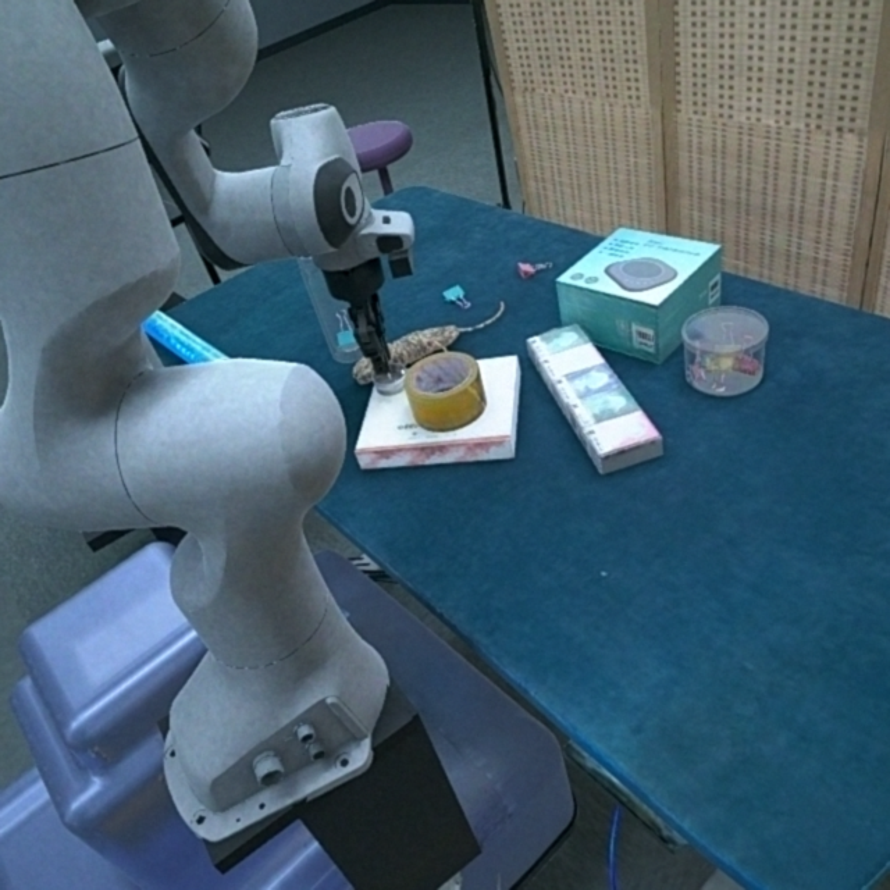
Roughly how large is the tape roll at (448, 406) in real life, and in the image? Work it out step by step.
True span ≈ 9.7 cm
Edges: (408, 401), (482, 383)
Apparent span = sqrt((482 - 408)^2 + (401 - 383)^2) = 76 px
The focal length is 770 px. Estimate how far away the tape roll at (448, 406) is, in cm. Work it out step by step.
Depth = focal length * true span / apparent span = 770 * 9.7 / 76 = 98.3 cm
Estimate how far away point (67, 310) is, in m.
0.43
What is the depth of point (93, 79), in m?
0.41
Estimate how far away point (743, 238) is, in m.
1.71
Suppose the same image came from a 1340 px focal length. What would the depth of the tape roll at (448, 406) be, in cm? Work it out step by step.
Depth = focal length * true span / apparent span = 1340 * 9.7 / 76 = 171.0 cm
